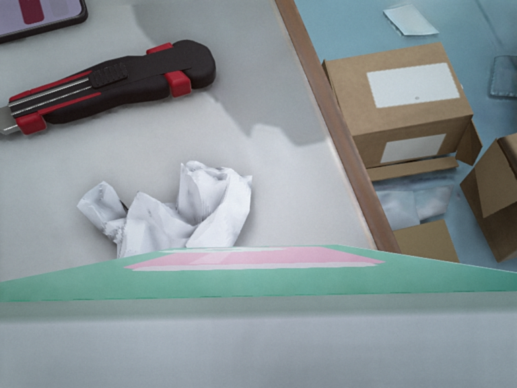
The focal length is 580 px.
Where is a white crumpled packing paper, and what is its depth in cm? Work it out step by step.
Position in the image: (208, 223)
Opposite edges: (86, 216), (250, 199)
Size in pixels = sqrt((250 - 86)^2 + (216 - 199)^2) = 165 px
Physical size: about 10.7 cm
Distance from the camera = focal length * physical size / size in pixels = 580 * 10.7 / 165 = 37.6 cm
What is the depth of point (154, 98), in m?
0.432
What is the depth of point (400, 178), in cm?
123.6
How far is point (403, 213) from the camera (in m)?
1.156
